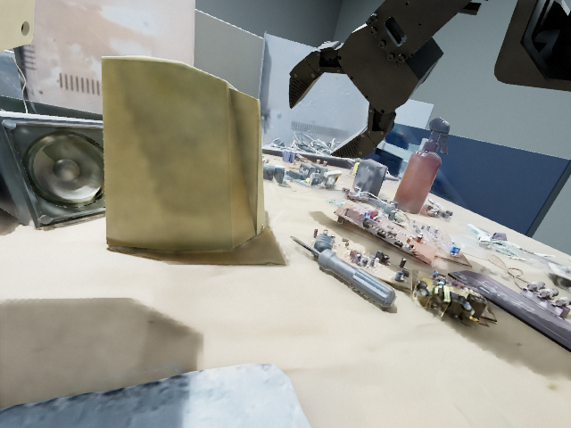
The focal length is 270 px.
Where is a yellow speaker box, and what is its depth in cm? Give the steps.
Position in the image: (194, 174)
Edge pixels: (180, 61), (186, 250)
Apparent size = √((186 − 180)² + (250 − 61)²) = 189 px
Real size ≈ 16.1 cm
Distance = focal length × real size / apparent size = 270 × 16.1 / 189 = 23.0 cm
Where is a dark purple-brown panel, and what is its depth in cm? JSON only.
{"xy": [504, 293], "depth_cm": 32.8}
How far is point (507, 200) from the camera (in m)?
1.272
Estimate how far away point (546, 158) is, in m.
1.161
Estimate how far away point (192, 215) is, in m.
0.252
